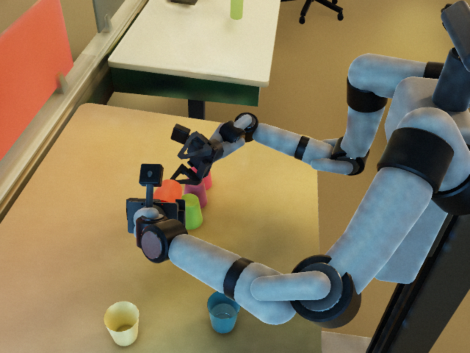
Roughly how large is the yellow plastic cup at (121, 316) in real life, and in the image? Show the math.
Real size ≈ 9.7 cm
Endpoints: (121, 301), (121, 345)
Size in pixels = 345 − 301 = 44 px
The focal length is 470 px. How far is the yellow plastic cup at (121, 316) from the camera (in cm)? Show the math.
Distance = focal length × real size ÷ size in pixels = 470 × 9.7 ÷ 44 = 103.6 cm
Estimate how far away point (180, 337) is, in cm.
107.6
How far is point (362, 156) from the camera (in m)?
1.140
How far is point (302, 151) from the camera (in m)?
1.208
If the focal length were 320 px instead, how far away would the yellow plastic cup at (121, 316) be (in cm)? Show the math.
Distance = focal length × real size ÷ size in pixels = 320 × 9.7 ÷ 44 = 70.5 cm
